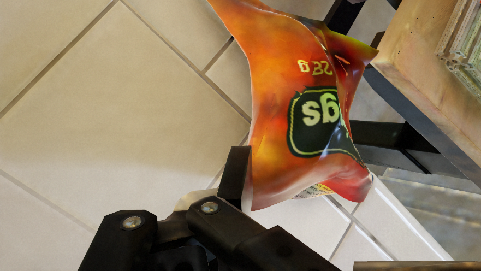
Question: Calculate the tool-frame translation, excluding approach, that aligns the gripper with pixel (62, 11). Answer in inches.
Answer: 5.8 inches to the left / 1.7 inches up

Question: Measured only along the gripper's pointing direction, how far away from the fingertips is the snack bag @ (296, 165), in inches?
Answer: approximately 1.3 inches

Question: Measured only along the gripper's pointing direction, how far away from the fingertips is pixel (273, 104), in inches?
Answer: approximately 2.2 inches

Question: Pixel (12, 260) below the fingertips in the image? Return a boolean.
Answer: true

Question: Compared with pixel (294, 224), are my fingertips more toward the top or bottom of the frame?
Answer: top

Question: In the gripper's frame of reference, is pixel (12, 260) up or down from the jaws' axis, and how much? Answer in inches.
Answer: 2.7 inches down

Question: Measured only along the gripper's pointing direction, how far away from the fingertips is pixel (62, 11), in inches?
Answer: approximately 2.9 inches

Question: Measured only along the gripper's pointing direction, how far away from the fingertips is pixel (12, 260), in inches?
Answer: approximately 0.8 inches

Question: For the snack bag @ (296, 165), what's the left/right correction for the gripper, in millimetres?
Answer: 26 millimetres to the left

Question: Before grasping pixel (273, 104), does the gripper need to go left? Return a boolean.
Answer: true

